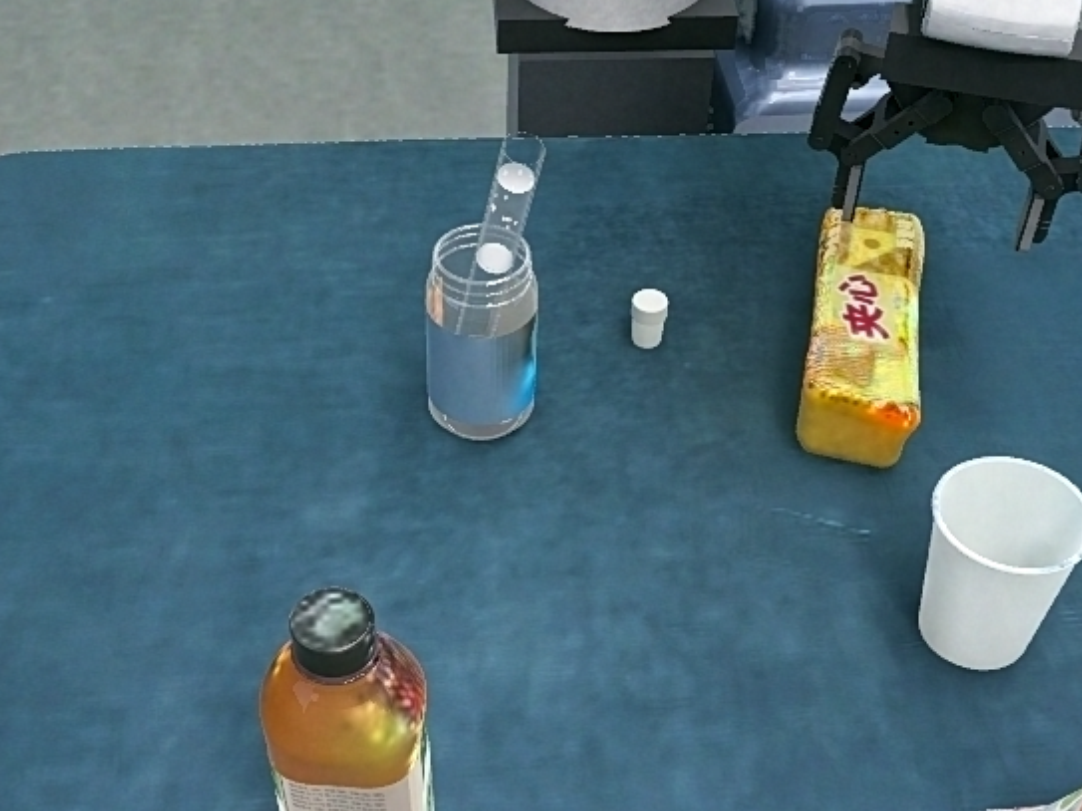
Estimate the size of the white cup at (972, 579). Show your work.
True size ≈ 10.3 cm
Edge pixels: (930, 646), (1045, 466)
Size in pixels = √((1045 − 930)² + (646 − 466)²) = 214 px
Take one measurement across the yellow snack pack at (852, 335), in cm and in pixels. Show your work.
True size ≈ 5.7 cm
Edge pixels: (811, 330), (918, 343)
Size in pixels = √((918 − 811)² + (343 − 330)²) = 108 px
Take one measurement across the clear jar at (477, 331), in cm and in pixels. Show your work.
True size ≈ 5.7 cm
Edge pixels: (426, 331), (535, 331)
Size in pixels = 535 − 426 = 109 px
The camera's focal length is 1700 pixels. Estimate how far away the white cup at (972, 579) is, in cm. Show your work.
Distance from the camera = focal length × true size ÷ size in pixels = 1700 × 10.3 ÷ 214 = 81.8 cm
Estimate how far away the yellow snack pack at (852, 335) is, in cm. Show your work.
Distance from the camera = focal length × true size ÷ size in pixels = 1700 × 5.7 ÷ 108 = 89.7 cm
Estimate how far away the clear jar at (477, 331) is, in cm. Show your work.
Distance from the camera = focal length × true size ÷ size in pixels = 1700 × 5.7 ÷ 109 = 88.9 cm
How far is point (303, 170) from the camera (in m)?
1.11
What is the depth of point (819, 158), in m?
1.12
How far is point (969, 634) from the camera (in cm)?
81.1
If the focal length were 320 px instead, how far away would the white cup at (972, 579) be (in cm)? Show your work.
Distance from the camera = focal length × true size ÷ size in pixels = 320 × 10.3 ÷ 214 = 15.4 cm
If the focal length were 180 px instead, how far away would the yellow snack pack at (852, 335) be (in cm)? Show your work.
Distance from the camera = focal length × true size ÷ size in pixels = 180 × 5.7 ÷ 108 = 9.5 cm
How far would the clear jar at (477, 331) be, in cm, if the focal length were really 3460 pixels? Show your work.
Distance from the camera = focal length × true size ÷ size in pixels = 3460 × 5.7 ÷ 109 = 180.9 cm
